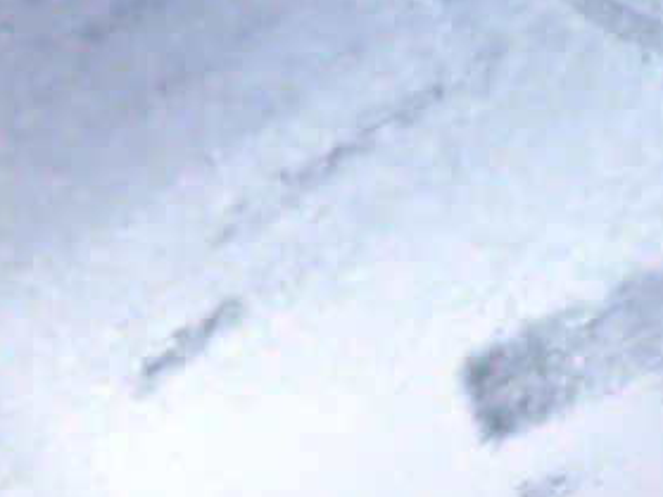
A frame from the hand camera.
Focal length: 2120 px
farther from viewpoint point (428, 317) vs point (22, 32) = Point (428, 317).
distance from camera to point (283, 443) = 15 cm.
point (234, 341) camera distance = 15 cm.
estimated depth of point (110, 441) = 15 cm.
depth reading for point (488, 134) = 15 cm.
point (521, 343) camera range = 16 cm.
